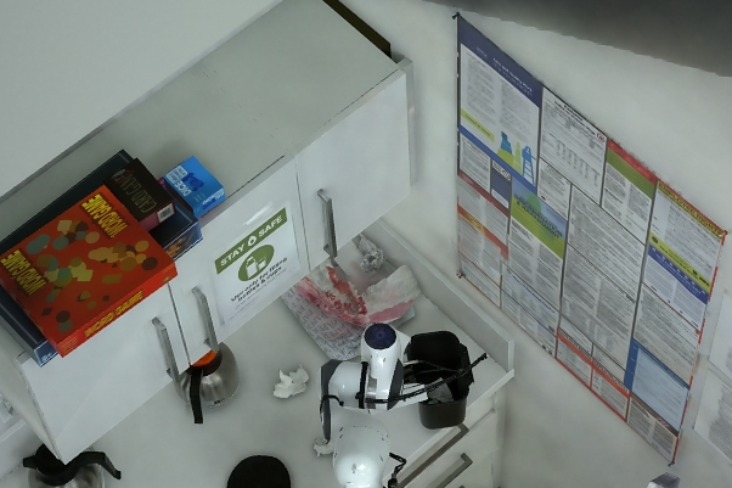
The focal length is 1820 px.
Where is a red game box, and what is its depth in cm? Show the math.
Position in the image: (97, 269)
Endpoints: (24, 311), (143, 226)
Span in the image = sqrt((143 - 24)^2 + (311 - 226)^2) = 146 px
Physical span ≈ 27.5 cm
Distance from the camera = focal length * physical span / span in the image = 1820 * 27.5 / 146 = 342.8 cm
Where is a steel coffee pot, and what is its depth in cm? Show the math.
Position in the image: (200, 390)
Endpoints: (184, 401), (238, 364)
Span in the image = sqrt((238 - 184)^2 + (401 - 364)^2) = 65 px
Physical span ≈ 15.7 cm
Distance from the camera = focal length * physical span / span in the image = 1820 * 15.7 / 65 = 439.6 cm
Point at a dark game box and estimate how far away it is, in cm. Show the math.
Position in the image: (156, 197)
Endpoints: (119, 169), (164, 220)
Span in the image = sqrt((164 - 119)^2 + (220 - 169)^2) = 68 px
Physical span ≈ 13.5 cm
Distance from the camera = focal length * physical span / span in the image = 1820 * 13.5 / 68 = 361.3 cm
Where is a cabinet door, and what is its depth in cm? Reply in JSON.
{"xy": [360, 150], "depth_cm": 384.2}
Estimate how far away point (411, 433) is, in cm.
433.9
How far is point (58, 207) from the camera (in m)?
3.550
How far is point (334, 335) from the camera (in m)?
4.445
